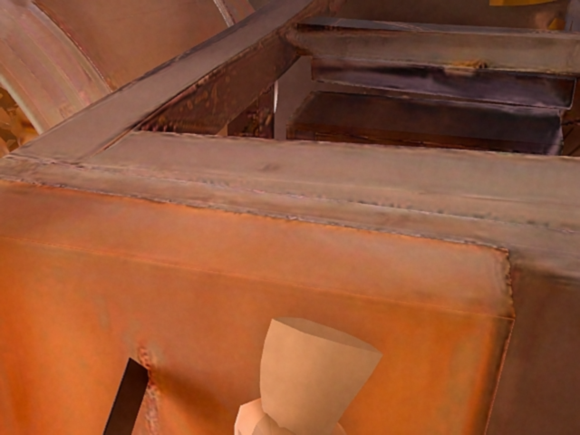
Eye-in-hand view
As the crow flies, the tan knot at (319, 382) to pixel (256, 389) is 2.4 cm.
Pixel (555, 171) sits 16.4 cm from the camera.
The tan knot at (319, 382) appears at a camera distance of 10.5 cm.
